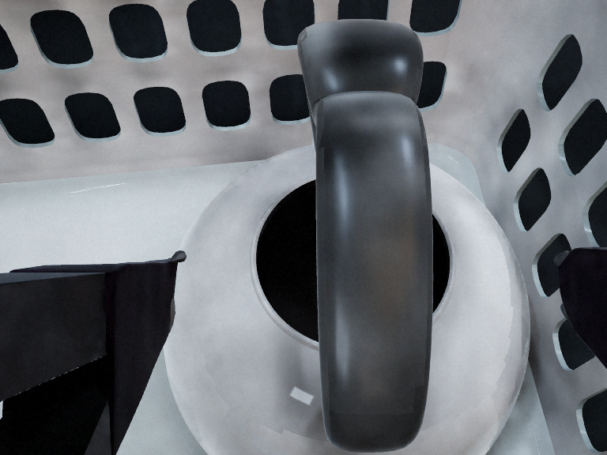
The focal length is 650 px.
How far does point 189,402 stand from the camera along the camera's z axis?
189mm

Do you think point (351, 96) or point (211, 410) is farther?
point (211, 410)

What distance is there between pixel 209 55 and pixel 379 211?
0.122 metres

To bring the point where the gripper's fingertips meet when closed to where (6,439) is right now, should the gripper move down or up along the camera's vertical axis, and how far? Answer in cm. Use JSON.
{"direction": "down", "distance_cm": 1.7}

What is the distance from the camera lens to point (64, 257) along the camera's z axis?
9.94 inches

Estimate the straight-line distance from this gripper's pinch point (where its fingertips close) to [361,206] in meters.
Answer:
0.023

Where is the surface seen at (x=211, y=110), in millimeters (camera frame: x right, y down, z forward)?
(-41, -52, 292)

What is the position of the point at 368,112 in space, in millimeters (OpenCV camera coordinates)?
(13, -23, 131)

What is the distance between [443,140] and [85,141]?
0.471 feet

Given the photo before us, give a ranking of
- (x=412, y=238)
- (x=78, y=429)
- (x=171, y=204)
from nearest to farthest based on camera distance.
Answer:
(x=78, y=429), (x=412, y=238), (x=171, y=204)

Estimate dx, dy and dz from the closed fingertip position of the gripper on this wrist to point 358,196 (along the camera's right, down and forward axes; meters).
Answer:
(0.000, -0.013, 0.021)

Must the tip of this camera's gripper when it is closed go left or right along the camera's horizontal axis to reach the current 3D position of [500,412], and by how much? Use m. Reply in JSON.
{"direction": "right", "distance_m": 0.045}

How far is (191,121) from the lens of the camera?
0.248 m

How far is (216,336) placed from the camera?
17.6 cm

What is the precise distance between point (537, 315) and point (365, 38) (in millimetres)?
126

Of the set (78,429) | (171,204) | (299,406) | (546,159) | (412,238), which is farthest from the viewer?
(171,204)

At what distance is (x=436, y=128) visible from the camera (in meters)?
0.268

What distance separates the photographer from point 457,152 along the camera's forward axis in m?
0.271

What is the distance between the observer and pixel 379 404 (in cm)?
12.8

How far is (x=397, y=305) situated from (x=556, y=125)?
0.113 metres

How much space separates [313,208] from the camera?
0.246 m

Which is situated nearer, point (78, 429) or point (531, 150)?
point (78, 429)

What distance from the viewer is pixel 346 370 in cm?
12.7

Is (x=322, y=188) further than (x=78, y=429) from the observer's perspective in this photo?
Yes

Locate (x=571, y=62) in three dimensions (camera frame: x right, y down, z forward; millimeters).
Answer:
(125, -77, 304)

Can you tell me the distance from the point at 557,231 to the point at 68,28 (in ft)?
0.796
